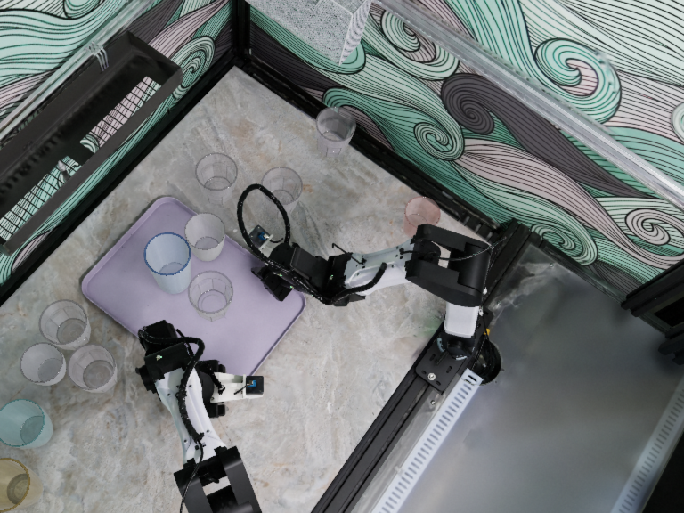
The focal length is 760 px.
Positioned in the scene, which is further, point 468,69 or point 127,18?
point 468,69

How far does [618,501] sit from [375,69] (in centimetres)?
96.9

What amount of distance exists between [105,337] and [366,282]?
1.760 feet

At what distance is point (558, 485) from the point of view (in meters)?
1.452

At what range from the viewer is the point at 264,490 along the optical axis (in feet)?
4.551

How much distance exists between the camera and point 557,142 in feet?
4.497

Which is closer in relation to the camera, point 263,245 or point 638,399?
point 263,245

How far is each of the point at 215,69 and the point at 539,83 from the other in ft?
2.479

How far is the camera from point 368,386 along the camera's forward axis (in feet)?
4.843

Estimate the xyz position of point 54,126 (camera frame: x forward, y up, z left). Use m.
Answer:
(1.231, 0.212, 0.466)

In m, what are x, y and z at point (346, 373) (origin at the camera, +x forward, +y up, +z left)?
(1.480, -0.228, -0.010)

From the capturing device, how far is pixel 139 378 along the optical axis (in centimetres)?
142.9

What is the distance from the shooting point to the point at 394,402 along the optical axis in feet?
4.856

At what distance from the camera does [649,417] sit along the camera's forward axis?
1.522m

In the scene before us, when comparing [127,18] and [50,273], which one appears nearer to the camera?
[127,18]

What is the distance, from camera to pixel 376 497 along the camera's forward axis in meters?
1.404

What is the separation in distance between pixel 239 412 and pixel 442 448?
15.46 inches
